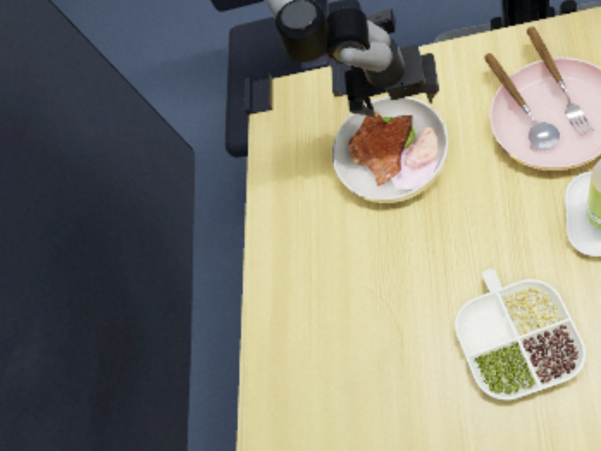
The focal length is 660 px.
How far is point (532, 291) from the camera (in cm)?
97.1
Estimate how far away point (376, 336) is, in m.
1.03
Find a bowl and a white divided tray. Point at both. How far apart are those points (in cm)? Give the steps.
Bowl: at (433, 119), depth ≈ 112.3 cm
White divided tray: at (486, 329), depth ≈ 97.7 cm
Offset in the image plane ≈ 33.8 cm
Depth offset = 112.3 − 97.7 = 14.6 cm
Total distance = √(offset in the image plane² + depth offset²) = √(33.8² + 14.6²) = 36.8 cm
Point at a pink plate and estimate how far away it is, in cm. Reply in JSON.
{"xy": [507, 126], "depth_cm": 108.9}
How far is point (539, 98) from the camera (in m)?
1.09
